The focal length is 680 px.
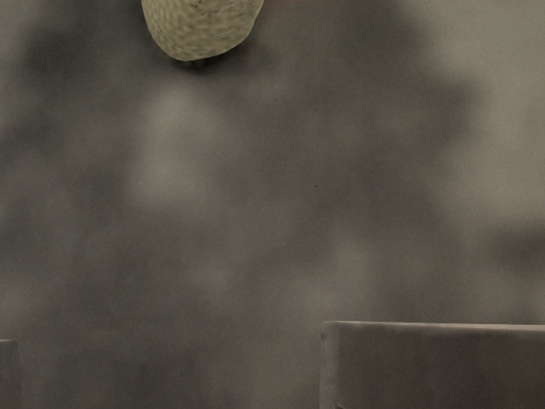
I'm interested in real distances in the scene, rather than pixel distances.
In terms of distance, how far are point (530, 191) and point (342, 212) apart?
51 mm

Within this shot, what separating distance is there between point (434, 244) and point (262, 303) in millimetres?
48

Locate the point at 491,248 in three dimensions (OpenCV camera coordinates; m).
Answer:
(0.058, 0.012, 0.183)

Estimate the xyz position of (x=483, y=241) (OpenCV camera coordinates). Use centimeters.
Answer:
(5.6, 1.0, 18.3)

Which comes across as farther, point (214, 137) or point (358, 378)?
point (214, 137)

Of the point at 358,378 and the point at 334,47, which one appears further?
the point at 334,47

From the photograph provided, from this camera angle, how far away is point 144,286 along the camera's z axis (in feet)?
0.582

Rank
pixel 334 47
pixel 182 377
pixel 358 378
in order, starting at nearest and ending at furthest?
pixel 358 378, pixel 182 377, pixel 334 47

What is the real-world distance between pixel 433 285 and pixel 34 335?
104mm

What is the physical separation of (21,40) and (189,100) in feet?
0.173

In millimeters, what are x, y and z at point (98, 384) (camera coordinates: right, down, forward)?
(-44, 46, 171)

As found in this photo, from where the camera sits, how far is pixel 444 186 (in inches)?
7.36

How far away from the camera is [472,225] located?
184 millimetres

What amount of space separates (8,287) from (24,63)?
6.4cm

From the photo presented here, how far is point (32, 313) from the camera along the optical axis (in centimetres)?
17.5

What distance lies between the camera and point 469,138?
191 millimetres

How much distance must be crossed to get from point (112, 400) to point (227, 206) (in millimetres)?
58

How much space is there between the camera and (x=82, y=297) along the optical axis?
0.176 metres

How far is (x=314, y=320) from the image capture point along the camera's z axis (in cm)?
17.7

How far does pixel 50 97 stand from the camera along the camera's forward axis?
0.190 m

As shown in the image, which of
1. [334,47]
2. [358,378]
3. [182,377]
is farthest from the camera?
[334,47]

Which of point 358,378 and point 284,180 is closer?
point 358,378

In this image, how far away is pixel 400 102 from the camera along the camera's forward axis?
0.193m
